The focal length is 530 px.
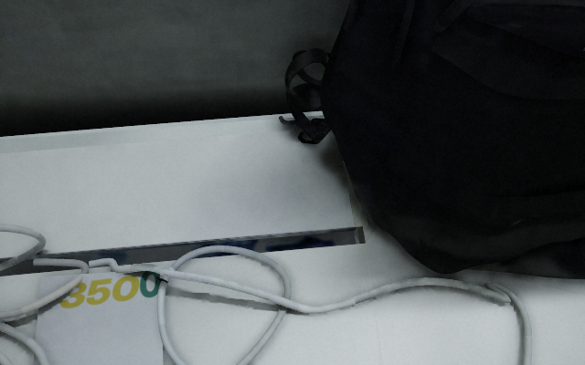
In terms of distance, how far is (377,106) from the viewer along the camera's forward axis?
0.470 meters

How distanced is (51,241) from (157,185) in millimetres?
124

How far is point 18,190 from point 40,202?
3.1cm

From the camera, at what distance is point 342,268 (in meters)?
0.557

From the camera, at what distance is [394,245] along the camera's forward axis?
22.43 inches

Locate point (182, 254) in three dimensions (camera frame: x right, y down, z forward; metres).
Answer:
(-0.139, 0.091, 0.675)

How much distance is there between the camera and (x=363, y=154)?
21.03 inches

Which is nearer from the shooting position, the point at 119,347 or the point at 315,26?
the point at 119,347

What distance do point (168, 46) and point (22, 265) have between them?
1.095ft

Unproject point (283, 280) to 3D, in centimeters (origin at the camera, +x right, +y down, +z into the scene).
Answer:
(-0.9, 10.0, 54.4)

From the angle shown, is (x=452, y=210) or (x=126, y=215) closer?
(x=452, y=210)

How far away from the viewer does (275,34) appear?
584 mm

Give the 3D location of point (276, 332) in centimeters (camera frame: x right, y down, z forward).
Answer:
(-1.6, 14.8, 52.6)

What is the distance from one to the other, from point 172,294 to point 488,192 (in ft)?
1.049

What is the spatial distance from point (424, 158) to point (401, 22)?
12.6 cm

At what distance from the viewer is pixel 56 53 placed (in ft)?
1.888

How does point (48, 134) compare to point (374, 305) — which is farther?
point (48, 134)

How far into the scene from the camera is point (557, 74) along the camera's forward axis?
1.216 ft

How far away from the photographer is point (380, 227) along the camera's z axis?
55.7 cm

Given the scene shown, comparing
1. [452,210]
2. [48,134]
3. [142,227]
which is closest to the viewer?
[452,210]

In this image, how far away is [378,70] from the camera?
0.444m

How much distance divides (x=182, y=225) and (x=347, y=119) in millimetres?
212

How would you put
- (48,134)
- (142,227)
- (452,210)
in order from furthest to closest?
(48,134) > (142,227) > (452,210)
